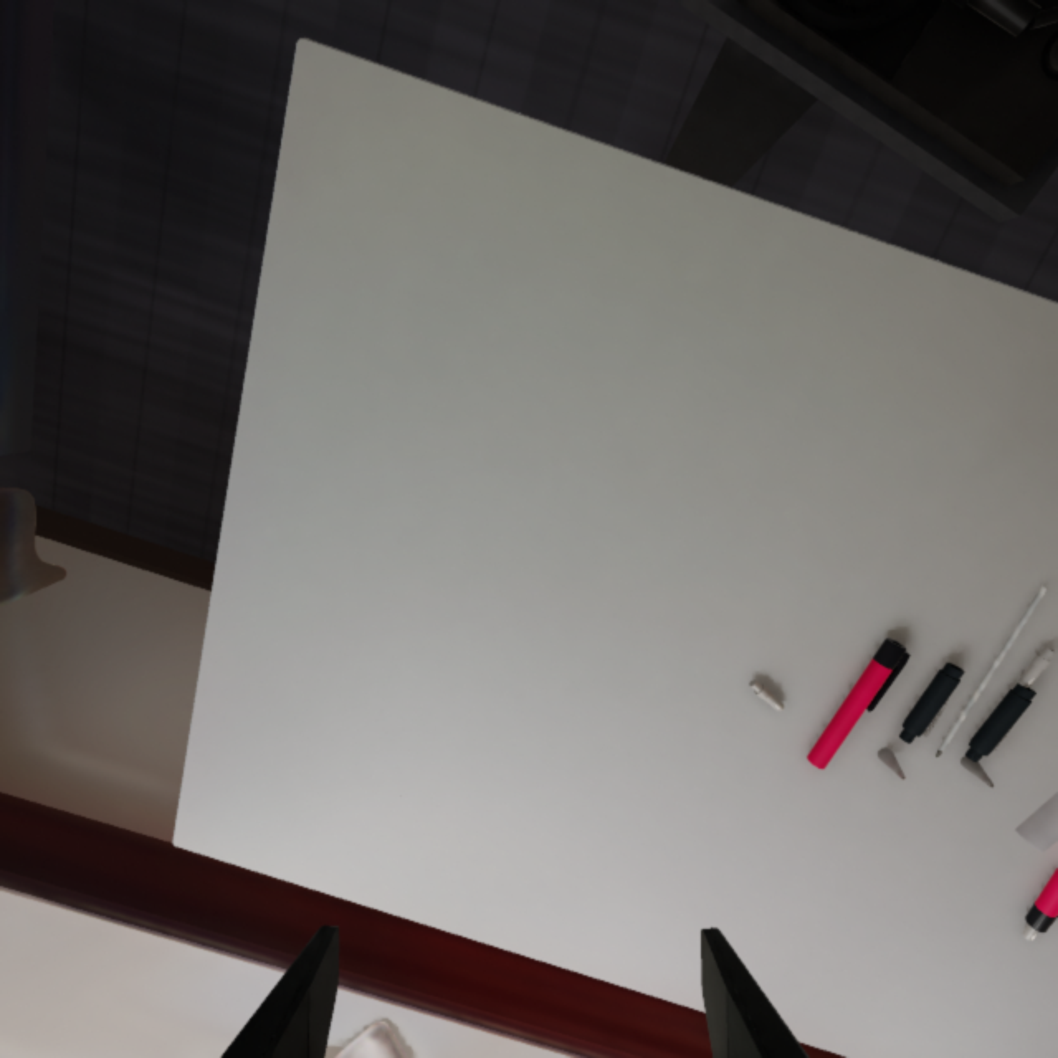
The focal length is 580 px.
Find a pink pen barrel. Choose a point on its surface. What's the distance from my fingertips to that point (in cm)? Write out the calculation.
Where the fingertips would meet: at (521, 1000), depth ≈ 10.4 cm
Pink pen barrel: at (881, 676), depth ≈ 29.4 cm
Ahead = object depth - fingertip depth = 29.4 - 10.4 = 19.0 cm
Right of the fingertips ≈ 17.9 cm
Down from the fingertips ≈ -1.0 cm
Distance = √(ahead² + right² + down²) = √(19.0² + 17.9² + (-1.0)²) = 26.1 cm
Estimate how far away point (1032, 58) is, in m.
0.210
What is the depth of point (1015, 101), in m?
0.214
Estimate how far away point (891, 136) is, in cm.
23.2
